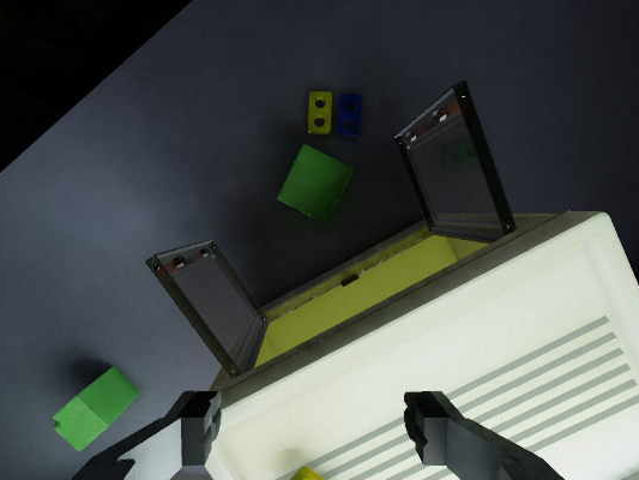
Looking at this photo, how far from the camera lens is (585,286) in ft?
0.508

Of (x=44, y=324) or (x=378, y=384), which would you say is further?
(x=44, y=324)

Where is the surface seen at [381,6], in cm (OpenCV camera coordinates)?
(6.8, -26.3, 28.1)

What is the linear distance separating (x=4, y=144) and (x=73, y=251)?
0.293m

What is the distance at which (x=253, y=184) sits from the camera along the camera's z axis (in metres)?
0.291

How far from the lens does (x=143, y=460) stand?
2.84 inches

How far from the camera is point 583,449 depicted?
167 mm

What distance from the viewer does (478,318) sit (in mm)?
153

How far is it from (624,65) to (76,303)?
71.8cm

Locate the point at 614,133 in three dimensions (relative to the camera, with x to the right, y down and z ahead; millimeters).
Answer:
(346, -125, 313)

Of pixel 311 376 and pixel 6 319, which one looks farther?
pixel 6 319

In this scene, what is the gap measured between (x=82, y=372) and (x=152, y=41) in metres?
0.421

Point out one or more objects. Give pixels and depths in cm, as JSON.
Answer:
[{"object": "yellow block", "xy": [325, 112], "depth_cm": 28.0}, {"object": "cabinet", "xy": [477, 225], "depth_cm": 20.5}, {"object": "green cube", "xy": [312, 177], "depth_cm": 23.4}]

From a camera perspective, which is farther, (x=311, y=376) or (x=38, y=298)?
(x=38, y=298)

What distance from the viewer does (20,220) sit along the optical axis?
27.7cm

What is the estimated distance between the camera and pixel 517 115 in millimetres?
303

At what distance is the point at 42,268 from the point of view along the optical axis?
28.4 centimetres

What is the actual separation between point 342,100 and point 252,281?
0.240m
